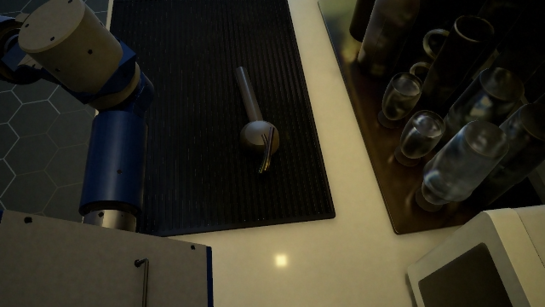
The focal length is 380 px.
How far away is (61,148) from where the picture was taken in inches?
67.64

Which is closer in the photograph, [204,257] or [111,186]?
[111,186]

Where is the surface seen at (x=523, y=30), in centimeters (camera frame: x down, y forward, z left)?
(-18.7, 57.5, -38.1)

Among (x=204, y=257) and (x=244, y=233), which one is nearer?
(x=204, y=257)

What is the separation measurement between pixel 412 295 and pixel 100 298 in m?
0.493

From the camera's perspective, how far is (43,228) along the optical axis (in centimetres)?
22.3

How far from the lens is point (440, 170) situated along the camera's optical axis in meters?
0.544

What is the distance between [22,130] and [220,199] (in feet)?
5.106

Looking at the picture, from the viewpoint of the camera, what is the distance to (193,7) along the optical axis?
897 millimetres

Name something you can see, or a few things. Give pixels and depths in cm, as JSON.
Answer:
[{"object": "coffee filter holder", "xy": [266, 136], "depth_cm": 67.5}, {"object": "stemmed glass", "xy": [390, 115], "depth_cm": 69.7}]

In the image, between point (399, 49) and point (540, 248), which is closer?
point (540, 248)

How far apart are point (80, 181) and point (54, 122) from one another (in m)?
0.365

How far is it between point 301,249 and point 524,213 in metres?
0.325

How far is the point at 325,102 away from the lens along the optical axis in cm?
77.1

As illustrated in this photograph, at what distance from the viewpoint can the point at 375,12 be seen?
0.687 meters

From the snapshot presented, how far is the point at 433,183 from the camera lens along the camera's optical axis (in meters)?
0.567

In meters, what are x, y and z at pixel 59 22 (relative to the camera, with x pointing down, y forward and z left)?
(-0.090, 0.260, 0.147)

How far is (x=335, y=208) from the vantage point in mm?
652
